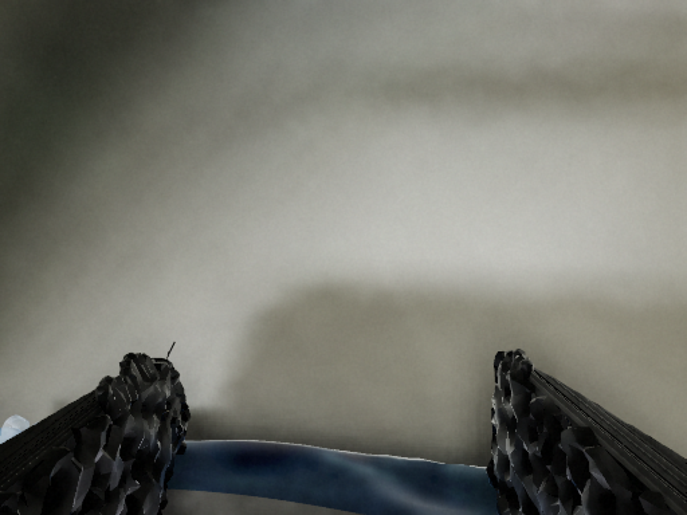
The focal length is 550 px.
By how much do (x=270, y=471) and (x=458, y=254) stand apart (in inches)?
2.18

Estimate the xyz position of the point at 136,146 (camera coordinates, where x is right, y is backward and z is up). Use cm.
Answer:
(-4.7, -12.5, 2.5)

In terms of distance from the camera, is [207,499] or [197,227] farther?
[197,227]

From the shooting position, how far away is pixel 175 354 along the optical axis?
10.1 cm

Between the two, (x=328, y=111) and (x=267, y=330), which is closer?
(x=267, y=330)

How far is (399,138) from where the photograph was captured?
12.5 cm

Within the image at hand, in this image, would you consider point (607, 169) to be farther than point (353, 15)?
No

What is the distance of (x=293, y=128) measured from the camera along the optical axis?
127 millimetres

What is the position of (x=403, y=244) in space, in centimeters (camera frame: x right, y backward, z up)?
(1.2, -11.1, 0.3)

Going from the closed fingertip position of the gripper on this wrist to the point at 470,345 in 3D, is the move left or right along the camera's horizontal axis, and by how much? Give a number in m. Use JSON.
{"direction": "right", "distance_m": 0.025}

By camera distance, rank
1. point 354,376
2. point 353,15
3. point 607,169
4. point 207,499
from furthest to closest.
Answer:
1. point 353,15
2. point 607,169
3. point 354,376
4. point 207,499

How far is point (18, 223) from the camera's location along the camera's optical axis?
0.378 feet

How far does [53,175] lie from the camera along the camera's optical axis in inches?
4.77

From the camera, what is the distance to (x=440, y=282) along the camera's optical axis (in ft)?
0.352

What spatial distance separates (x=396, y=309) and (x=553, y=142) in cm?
5.5

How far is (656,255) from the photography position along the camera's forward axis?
10.9cm

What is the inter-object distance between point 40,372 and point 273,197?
5.5cm

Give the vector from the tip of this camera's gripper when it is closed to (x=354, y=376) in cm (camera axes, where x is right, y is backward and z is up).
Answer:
(0.3, -1.7, -0.1)

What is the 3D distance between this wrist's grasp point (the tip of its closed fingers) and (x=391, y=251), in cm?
3.8

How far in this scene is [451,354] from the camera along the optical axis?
0.329ft

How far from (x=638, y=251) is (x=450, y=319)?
41 millimetres

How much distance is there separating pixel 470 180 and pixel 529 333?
0.036 metres

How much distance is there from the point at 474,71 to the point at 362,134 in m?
0.034

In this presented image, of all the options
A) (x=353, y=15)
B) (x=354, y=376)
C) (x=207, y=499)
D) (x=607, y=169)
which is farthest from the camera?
(x=353, y=15)

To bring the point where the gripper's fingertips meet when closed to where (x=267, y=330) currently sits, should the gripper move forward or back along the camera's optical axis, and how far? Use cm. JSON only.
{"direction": "forward", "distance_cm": 2.1}

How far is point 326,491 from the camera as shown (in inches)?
3.06

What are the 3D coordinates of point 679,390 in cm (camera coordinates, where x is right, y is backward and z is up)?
(5.9, -9.6, -2.3)
